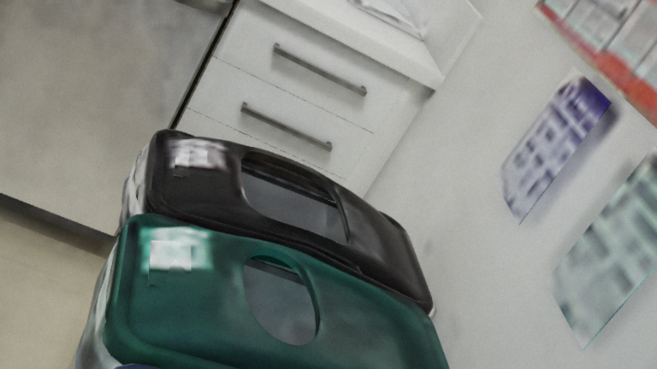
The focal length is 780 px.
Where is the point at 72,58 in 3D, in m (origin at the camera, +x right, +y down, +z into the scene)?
(-0.568, -0.280, 1.722)

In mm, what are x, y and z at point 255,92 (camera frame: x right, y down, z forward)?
(-170, -214, 1810)

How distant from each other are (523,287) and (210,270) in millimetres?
478

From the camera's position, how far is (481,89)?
1594 mm

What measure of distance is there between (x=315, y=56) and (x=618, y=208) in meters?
0.908

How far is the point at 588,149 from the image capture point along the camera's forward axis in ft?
3.820

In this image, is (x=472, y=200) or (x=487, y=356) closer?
(x=487, y=356)

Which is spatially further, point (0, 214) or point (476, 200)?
point (0, 214)

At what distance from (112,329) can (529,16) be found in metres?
1.034

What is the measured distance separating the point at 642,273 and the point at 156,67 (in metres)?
1.169

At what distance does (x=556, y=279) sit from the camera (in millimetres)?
1103

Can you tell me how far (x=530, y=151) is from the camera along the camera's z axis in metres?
1.311

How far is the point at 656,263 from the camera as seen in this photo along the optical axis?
0.938 meters

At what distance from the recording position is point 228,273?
1025 mm

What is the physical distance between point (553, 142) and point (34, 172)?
1.216 m

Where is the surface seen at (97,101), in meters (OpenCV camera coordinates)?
(-0.529, -0.191, 1.774)

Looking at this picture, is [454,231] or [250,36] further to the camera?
[250,36]

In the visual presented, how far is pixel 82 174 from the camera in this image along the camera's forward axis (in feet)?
6.106

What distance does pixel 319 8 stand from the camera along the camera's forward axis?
5.626 ft

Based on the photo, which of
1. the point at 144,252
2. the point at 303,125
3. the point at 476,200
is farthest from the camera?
the point at 303,125

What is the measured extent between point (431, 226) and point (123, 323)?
0.784 meters

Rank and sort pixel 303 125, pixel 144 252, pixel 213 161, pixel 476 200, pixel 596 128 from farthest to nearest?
pixel 303 125 > pixel 476 200 > pixel 213 161 > pixel 596 128 > pixel 144 252

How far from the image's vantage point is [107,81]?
5.754 ft
